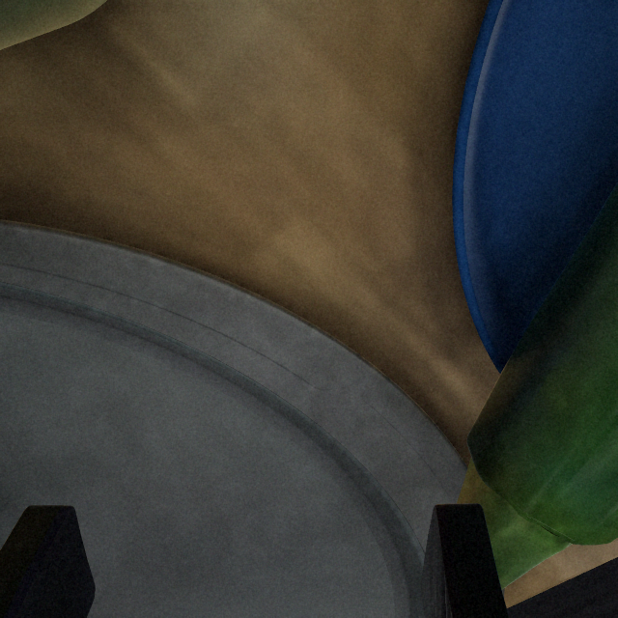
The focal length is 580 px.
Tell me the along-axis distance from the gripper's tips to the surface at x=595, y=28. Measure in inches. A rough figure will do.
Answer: 2 inches
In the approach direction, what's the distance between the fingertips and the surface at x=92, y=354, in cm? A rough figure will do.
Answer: 6 centimetres
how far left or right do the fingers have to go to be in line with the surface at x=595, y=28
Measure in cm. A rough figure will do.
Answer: 6 centimetres to the right
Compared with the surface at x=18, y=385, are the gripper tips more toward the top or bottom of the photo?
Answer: bottom
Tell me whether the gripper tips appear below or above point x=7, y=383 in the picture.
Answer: below
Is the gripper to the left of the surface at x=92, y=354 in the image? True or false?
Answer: false
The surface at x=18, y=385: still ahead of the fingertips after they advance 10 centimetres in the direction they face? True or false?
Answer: false
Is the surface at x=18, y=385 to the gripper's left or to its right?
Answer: left
